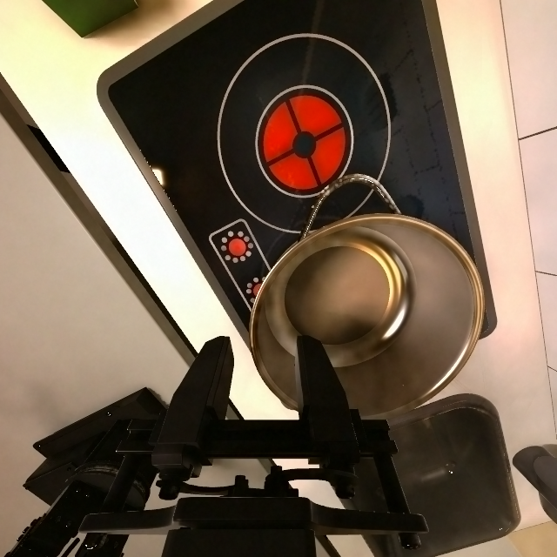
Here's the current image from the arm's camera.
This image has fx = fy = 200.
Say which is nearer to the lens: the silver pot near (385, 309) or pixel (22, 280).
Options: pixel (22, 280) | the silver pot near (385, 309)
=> the silver pot near (385, 309)
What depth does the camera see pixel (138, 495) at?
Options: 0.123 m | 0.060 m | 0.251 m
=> 0.251 m
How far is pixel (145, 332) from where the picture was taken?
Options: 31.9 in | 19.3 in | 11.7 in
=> 11.7 in
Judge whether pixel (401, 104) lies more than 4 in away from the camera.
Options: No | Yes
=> Yes
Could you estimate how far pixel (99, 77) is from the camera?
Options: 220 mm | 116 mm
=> 116 mm
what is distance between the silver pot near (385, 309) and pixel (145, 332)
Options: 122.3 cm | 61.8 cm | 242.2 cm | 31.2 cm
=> 31.2 cm
